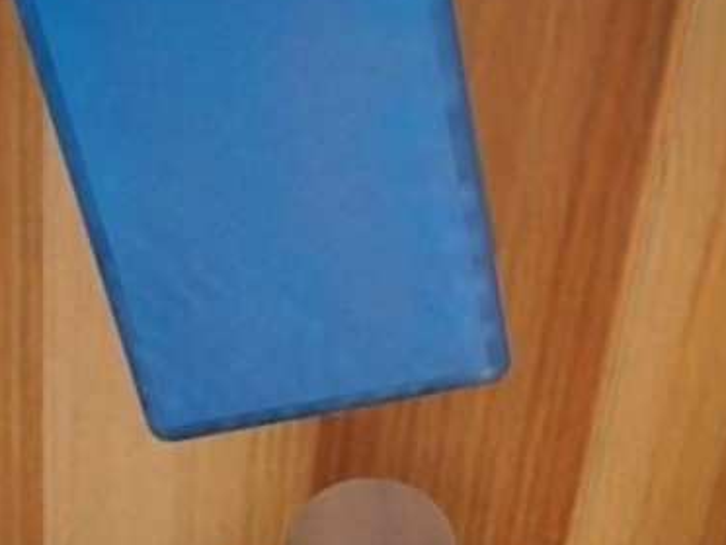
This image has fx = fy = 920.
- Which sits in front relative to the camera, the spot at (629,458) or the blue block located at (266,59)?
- The blue block located at (266,59).
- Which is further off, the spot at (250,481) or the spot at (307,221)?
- The spot at (250,481).
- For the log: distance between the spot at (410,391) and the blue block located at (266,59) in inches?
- Approx. 1.0 inches.
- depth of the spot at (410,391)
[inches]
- Approx. 2.7 inches.
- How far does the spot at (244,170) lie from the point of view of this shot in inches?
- Approx. 2.5 inches.
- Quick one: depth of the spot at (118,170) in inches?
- Approx. 2.5 inches.
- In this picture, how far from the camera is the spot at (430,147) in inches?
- Approx. 2.5 inches.
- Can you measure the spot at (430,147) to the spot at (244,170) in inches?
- Approx. 0.5 inches.
